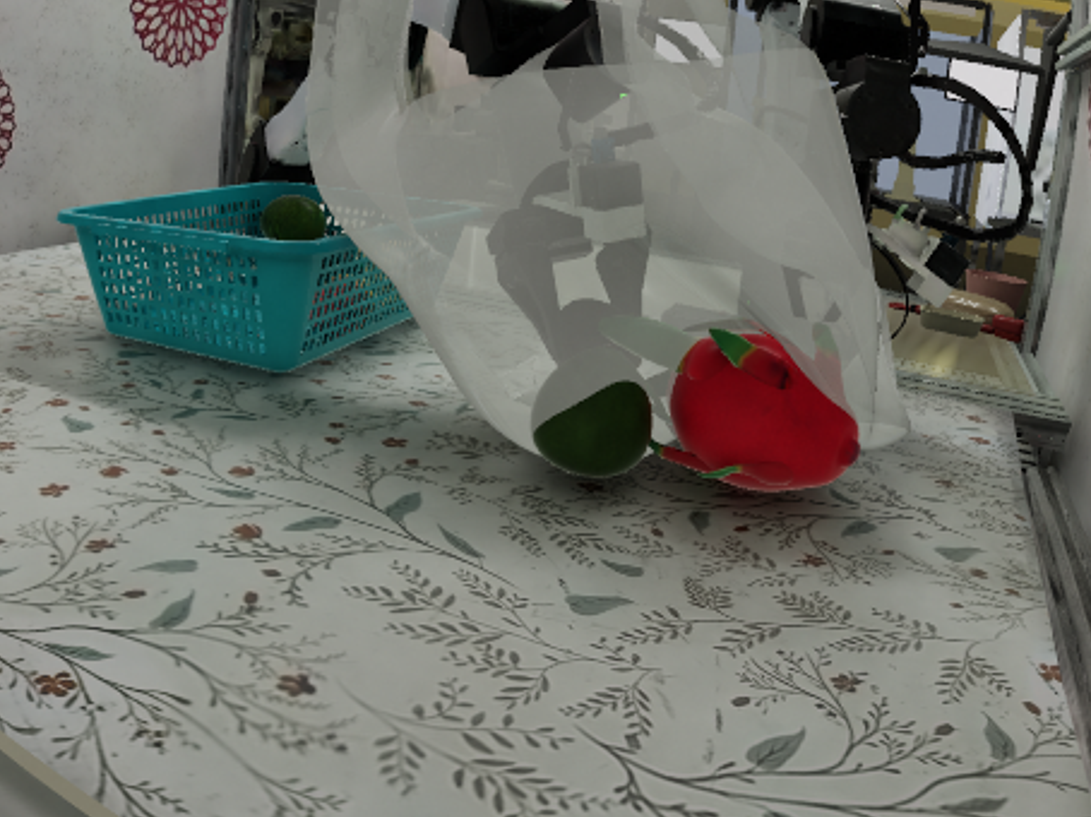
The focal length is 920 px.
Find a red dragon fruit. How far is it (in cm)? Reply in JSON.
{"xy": [799, 438], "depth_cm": 49.8}
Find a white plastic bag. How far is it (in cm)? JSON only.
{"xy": [585, 186], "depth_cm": 43.5}
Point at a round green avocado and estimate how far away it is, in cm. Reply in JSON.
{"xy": [623, 426], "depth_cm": 51.8}
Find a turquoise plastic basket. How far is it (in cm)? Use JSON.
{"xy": [275, 342], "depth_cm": 65.6}
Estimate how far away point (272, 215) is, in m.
0.91
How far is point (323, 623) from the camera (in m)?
0.36
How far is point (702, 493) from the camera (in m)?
0.54
